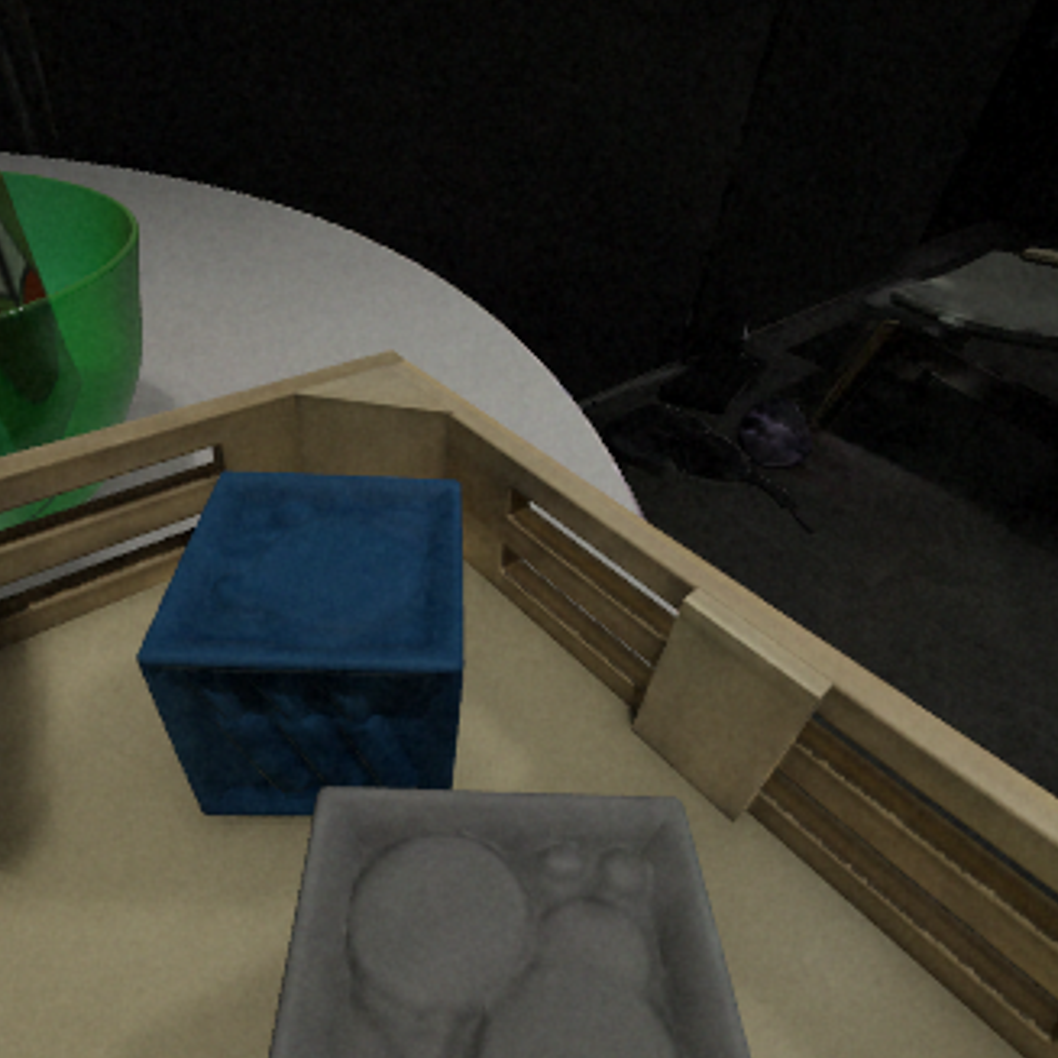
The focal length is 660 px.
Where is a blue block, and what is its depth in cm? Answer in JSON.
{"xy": [292, 648], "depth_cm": 11.3}
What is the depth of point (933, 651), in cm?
121.2
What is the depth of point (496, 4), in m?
1.016
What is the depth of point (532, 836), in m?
0.094
